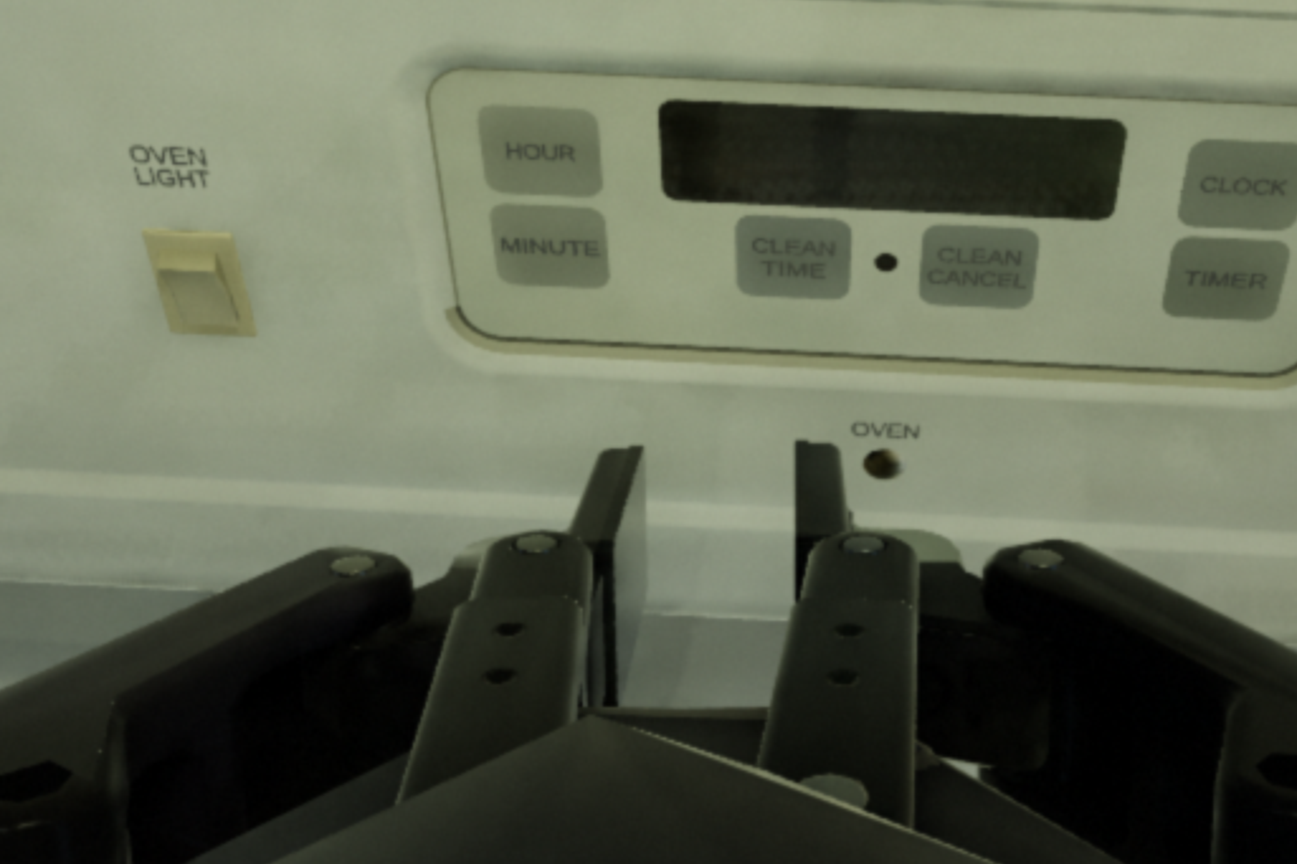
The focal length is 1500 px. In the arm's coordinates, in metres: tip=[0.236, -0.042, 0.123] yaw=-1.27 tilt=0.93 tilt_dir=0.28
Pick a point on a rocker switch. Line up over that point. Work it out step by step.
Rocker switch: at (206, 302)
Going straight down, the gripper lands: below the picture
Error right in the picture ≈ -0.085 m
Error up in the picture ≈ 0.044 m
Picture right, in the arm's axes = (cos(yaw), sin(yaw)) = (cos(-1.27), sin(-1.27)) = (0.296, -0.955)
Picture up, in the arm's axes = (-sin(yaw), cos(yaw)) = (0.955, 0.296)
Move = error right × picture right + error up × picture up = -0.085 × (0.296, -0.955) + 0.044 × (0.955, 0.296) = (0.017, 0.094) m
Target = tip + move = (0.236, -0.042) + (0.017, 0.094) = (0.253, 0.052) m
Length of the move = √(0.017² + 0.094²) = 0.096 m
Lined up to begin with (within 0.02 m)? 0.096 ≥ 0.02, so no
